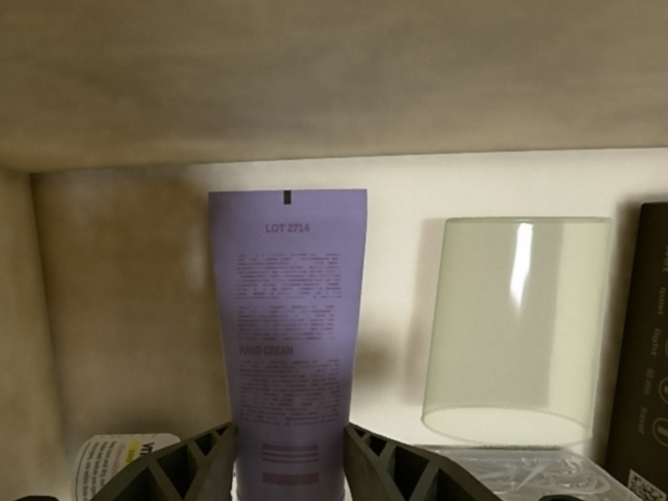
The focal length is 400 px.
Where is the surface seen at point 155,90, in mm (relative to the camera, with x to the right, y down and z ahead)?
(-30, -26, 66)

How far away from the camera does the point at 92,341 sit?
13.9cm

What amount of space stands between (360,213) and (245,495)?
0.267 feet

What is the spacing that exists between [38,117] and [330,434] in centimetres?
9.5

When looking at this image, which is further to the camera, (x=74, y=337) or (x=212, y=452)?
(x=74, y=337)

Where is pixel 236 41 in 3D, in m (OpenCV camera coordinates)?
(-0.013, -0.026, 0.053)

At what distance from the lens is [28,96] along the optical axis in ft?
0.205

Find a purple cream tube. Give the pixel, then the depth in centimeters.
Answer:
(292,300), 10.4 centimeters

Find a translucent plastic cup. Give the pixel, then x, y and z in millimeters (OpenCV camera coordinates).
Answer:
(534,286), at (56, 12, 127)

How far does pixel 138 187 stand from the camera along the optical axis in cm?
13.8

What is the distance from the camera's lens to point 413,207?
152mm

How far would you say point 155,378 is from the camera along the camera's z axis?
0.143 meters

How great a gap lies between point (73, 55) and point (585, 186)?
6.32 inches

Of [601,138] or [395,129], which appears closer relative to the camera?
[395,129]

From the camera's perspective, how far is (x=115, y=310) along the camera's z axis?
13.9 centimetres

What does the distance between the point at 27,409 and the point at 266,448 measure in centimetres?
9.4

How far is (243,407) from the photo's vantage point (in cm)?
9.8

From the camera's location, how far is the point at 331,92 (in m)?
0.077

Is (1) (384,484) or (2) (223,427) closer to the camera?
(1) (384,484)
